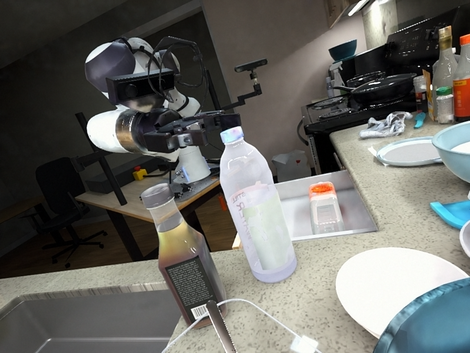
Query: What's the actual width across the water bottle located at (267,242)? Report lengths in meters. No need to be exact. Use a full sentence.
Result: The span of the water bottle located at (267,242) from edge to edge is 0.08 metres.
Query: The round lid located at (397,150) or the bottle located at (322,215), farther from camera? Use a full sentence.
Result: As for the round lid located at (397,150) and the bottle located at (322,215), the farther away is the round lid.
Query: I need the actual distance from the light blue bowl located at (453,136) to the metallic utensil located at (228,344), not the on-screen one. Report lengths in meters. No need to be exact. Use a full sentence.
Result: In the real scene, the light blue bowl located at (453,136) and the metallic utensil located at (228,344) are separated by 0.60 metres, point to point.
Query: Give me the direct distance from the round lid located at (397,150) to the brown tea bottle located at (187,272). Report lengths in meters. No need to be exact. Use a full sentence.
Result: The Euclidean distance from the round lid located at (397,150) to the brown tea bottle located at (187,272) measures 0.71 metres.
